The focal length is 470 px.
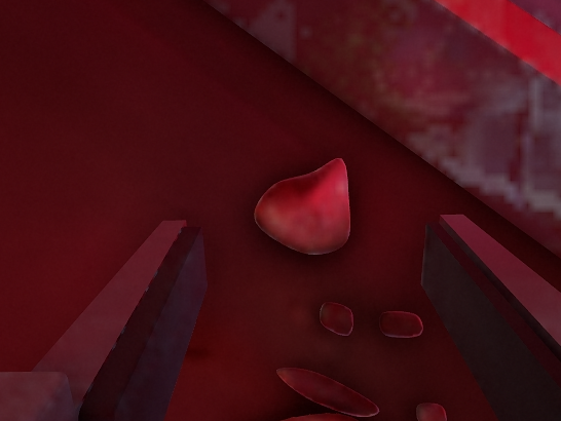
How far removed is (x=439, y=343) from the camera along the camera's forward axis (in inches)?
4.20

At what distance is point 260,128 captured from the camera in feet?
0.38

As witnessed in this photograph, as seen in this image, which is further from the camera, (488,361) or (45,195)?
(45,195)

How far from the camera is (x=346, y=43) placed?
0.09 meters

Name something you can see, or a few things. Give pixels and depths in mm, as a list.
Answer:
- garlic clove (295, 208): 98 mm

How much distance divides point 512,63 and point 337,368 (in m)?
0.07

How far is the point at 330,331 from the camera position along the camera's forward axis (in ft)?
0.35

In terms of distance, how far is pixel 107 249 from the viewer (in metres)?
0.11

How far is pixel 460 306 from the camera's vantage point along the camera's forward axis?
0.211ft

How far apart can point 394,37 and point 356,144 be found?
3.7 cm

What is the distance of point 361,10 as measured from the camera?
80 mm

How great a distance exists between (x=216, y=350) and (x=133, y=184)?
0.147 ft

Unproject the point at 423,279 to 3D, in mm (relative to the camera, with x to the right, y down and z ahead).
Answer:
(25, 12, 82)

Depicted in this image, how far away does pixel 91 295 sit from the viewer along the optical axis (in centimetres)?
11.0

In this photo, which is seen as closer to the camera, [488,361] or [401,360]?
[488,361]

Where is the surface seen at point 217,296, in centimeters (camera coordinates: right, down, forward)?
(-1.5, 2.0, 11.0)

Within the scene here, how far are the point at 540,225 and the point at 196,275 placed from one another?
0.248ft
